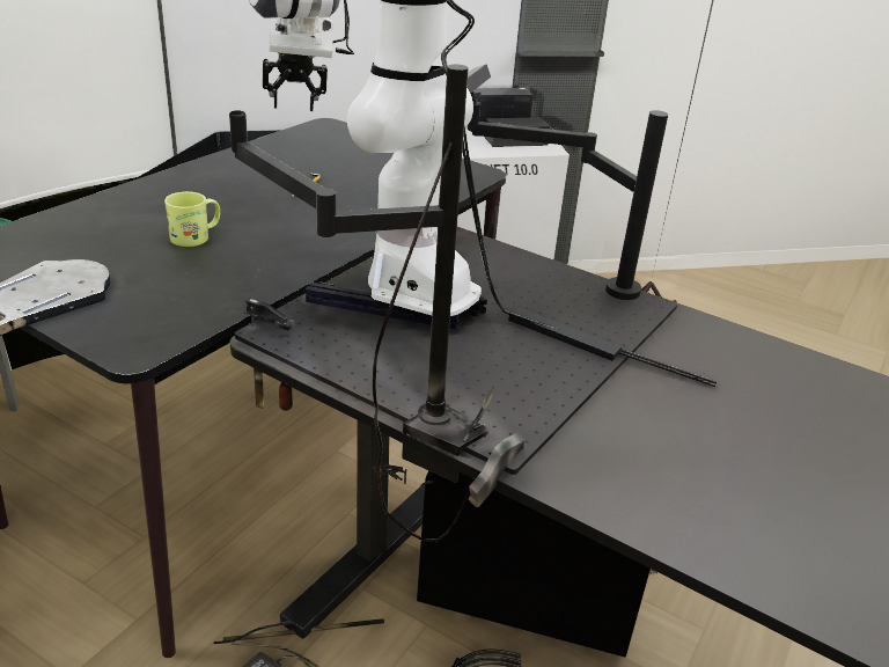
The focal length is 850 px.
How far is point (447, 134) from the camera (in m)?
1.11
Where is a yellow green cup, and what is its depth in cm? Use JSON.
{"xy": [185, 228], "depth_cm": 185.8}
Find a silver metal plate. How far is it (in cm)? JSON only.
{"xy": [80, 288], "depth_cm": 166.2}
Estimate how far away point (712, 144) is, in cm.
335.6
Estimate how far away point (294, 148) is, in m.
2.43
